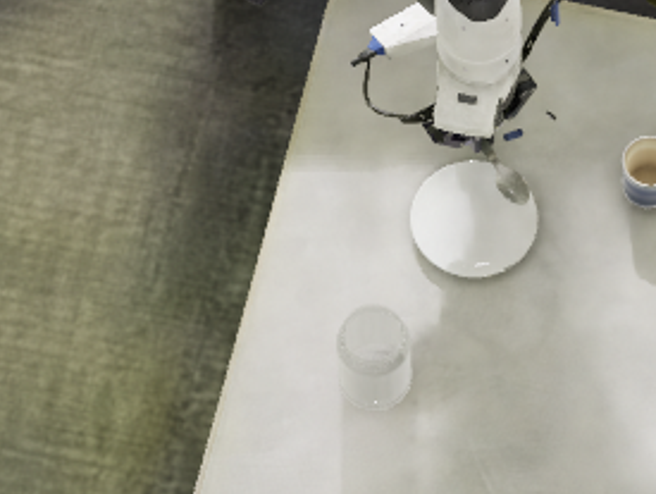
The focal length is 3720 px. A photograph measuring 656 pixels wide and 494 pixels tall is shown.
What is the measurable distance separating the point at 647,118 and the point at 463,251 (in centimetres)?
26.4

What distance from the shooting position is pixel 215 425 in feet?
13.241

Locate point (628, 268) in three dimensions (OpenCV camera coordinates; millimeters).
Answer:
(330, 24, 4096)

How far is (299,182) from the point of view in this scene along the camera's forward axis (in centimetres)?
414.7

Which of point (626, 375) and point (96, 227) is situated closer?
point (626, 375)

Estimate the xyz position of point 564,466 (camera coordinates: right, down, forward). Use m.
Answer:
(0.254, 0.236, 4.007)

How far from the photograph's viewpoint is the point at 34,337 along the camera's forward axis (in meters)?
4.559

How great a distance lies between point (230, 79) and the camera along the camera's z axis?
15.385 ft

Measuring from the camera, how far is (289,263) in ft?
13.479

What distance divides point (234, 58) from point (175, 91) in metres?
0.088

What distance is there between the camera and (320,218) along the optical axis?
412.9 centimetres

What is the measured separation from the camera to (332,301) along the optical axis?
4089 millimetres

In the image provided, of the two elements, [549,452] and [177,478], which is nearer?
[549,452]

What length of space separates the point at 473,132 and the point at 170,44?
0.907m

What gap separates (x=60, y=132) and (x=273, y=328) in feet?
2.262

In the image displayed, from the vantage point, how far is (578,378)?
4046mm
